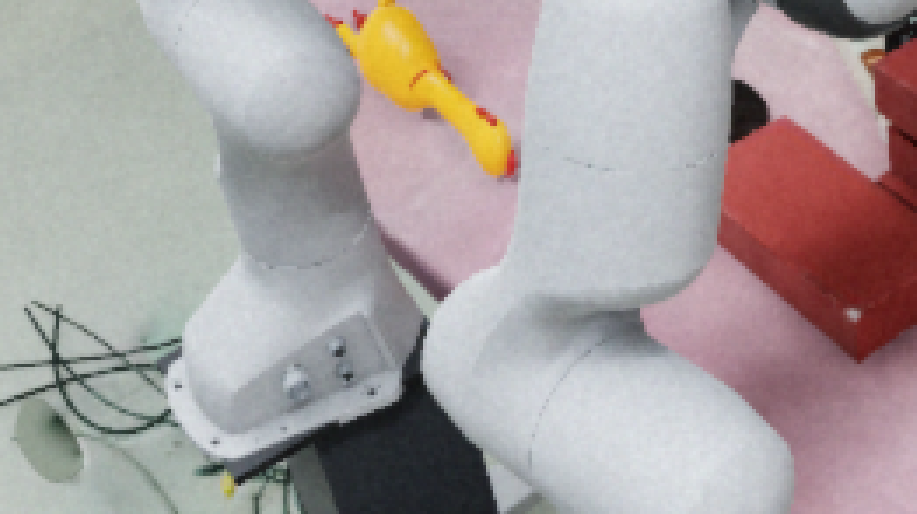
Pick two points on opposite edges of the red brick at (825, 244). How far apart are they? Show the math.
Real size ≈ 12.8 cm
Endpoints: (780, 297), (876, 185)
Size in the image = sqrt((876 - 780)^2 + (297 - 185)^2) = 148 px
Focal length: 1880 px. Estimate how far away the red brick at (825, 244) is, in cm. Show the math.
Depth = focal length * real size / size in the image = 1880 * 12.8 / 148 = 162.6 cm
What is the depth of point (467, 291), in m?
1.108
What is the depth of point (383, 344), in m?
1.562
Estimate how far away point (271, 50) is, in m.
1.336
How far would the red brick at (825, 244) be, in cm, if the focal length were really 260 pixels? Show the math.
Depth = focal length * real size / size in the image = 260 * 12.8 / 148 = 22.5 cm
